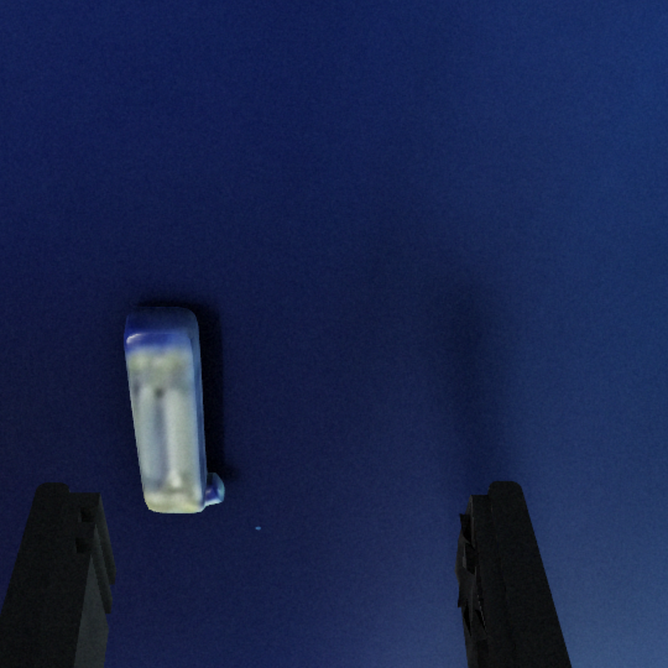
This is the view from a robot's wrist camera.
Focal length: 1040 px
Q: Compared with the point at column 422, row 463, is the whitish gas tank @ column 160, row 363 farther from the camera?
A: No
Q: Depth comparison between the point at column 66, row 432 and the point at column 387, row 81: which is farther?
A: The point at column 66, row 432
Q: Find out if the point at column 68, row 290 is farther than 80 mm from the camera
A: Yes
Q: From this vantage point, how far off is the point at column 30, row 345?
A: ~215 mm
